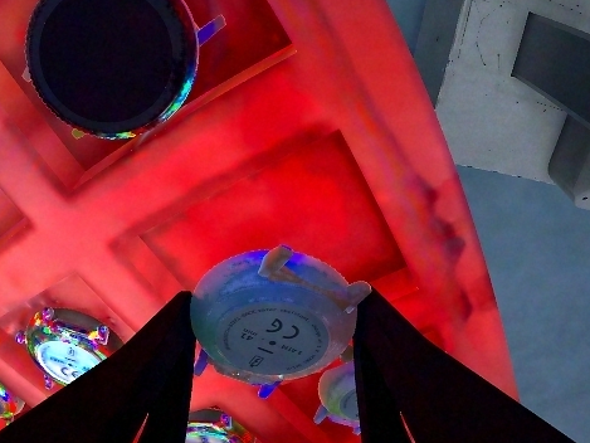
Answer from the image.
which one closer to camera, pixel <258, 351> or pixel <136, 419>? Answer: Pixel <136, 419> sits closer.
Measure the straight-line distance from the round watch at pixel <283, 327> to pixel <287, 195>. Measure in millimetres. Answer: Somewhere around 38 millimetres.
How far from the camera would you say pixel <287, 195> is? Measure in millimetres. Answer: I'd estimate 124 millimetres.
